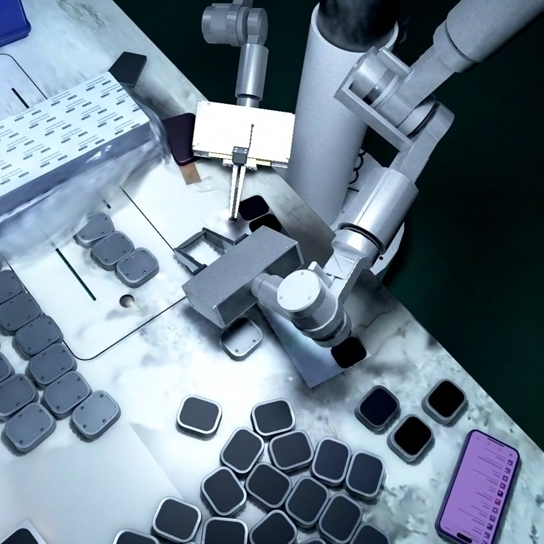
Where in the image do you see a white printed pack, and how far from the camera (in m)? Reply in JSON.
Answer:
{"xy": [72, 175], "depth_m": 1.058}

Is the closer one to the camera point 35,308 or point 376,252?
point 376,252

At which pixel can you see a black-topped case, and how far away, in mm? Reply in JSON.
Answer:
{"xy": [307, 500], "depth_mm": 883}

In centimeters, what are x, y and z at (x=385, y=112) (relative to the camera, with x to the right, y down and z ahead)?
(14.9, -21.1, 84.8)

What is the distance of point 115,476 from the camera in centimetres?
89.8

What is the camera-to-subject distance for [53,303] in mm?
1011

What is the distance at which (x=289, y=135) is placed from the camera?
1078 millimetres

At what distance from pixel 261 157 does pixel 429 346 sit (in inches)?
16.35

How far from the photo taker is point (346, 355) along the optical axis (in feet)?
3.309

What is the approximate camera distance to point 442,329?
186.9 centimetres

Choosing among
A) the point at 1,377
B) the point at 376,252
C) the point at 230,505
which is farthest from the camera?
the point at 1,377

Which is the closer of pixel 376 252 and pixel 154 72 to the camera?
pixel 376 252

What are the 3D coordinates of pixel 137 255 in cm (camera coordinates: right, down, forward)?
(-21.7, -2.6, 104.0)

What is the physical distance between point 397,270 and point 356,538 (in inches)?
46.22

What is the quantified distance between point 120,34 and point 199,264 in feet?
1.920

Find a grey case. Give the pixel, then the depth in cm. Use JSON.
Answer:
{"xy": [103, 250], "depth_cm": 103.9}

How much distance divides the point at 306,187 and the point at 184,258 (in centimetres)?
55.0

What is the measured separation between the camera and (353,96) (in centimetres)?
83.7

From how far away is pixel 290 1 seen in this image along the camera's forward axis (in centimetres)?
245.6

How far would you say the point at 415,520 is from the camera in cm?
90.4
